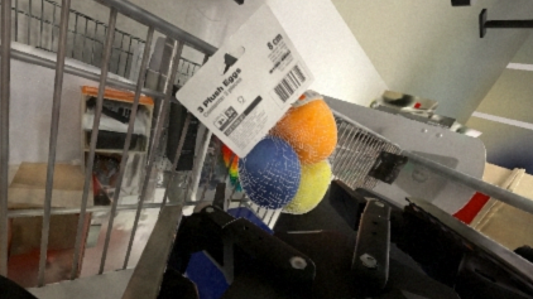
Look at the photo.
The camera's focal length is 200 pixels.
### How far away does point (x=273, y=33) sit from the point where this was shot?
15.9 centimeters

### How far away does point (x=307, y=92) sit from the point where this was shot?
18.7 centimeters

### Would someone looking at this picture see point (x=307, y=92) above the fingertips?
yes

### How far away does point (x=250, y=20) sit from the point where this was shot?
15.1 centimeters

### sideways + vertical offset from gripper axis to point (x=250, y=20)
left by 2.1 centimeters and up by 12.9 centimeters

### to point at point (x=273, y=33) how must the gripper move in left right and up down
left by 0.2 centimeters and up by 12.3 centimeters

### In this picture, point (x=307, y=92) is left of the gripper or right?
right

